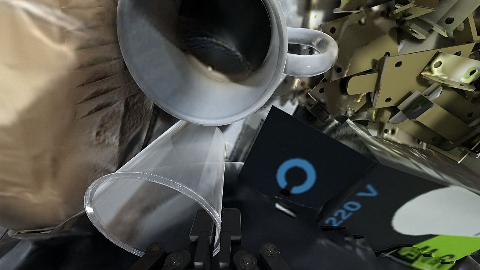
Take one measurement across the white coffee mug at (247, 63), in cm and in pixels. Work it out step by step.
True span: about 10.6 cm
Edge pixels: (125, 63), (335, 63)
Span in pixels = 335 - 125 = 210 px
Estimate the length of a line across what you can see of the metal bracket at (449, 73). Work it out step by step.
True span: about 2.0 cm
Edge pixels: (446, 85), (454, 54)
Span in pixels = sqrt((454 - 446)^2 + (85 - 54)^2) = 32 px
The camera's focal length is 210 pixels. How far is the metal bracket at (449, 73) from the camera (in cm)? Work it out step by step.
Distance from the camera = focal length * true span / span in pixels = 210 * 2.0 / 32 = 13.1 cm
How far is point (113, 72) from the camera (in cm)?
10.8
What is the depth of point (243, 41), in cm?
15.5
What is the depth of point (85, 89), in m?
0.097
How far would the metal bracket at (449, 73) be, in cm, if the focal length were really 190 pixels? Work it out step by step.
Distance from the camera = focal length * true span / span in pixels = 190 * 2.0 / 32 = 11.9 cm
